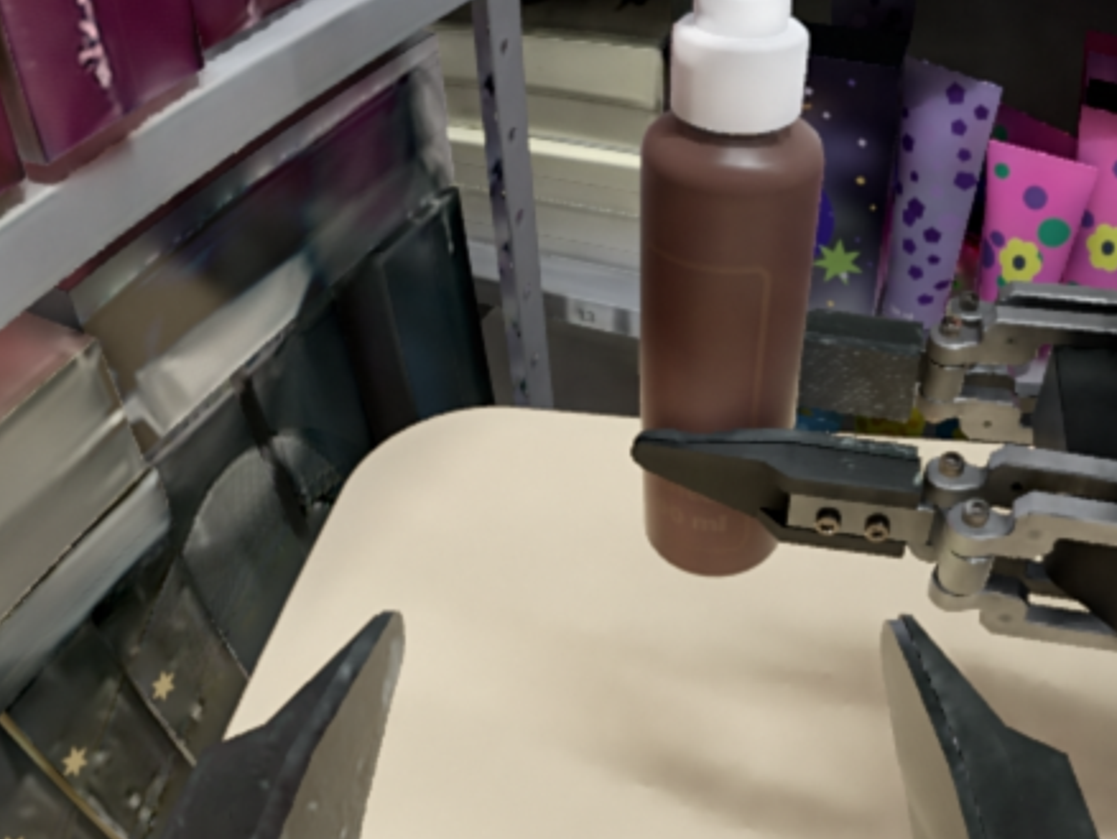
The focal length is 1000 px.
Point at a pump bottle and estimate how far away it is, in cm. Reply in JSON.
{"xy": [707, 210], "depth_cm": 17.5}
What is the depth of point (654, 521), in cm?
23.2
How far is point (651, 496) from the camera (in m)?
0.228
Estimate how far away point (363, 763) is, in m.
0.104
